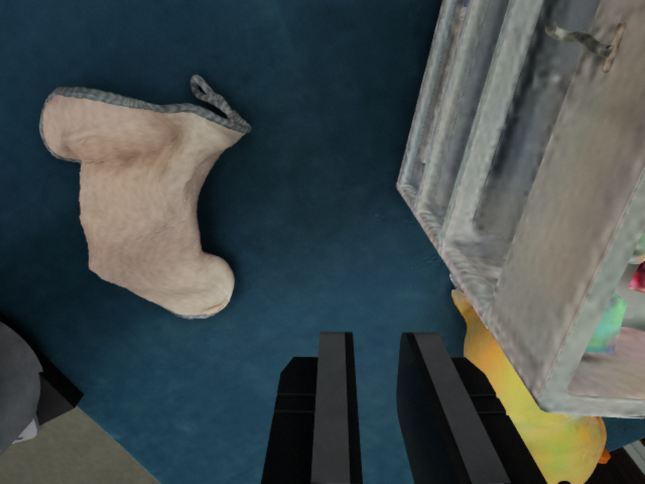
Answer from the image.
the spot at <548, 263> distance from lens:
13.8 cm
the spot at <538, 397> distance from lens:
13.4 cm
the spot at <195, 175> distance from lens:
30.9 cm
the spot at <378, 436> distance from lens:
47.0 cm
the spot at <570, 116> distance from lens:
13.7 cm
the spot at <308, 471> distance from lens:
6.1 cm
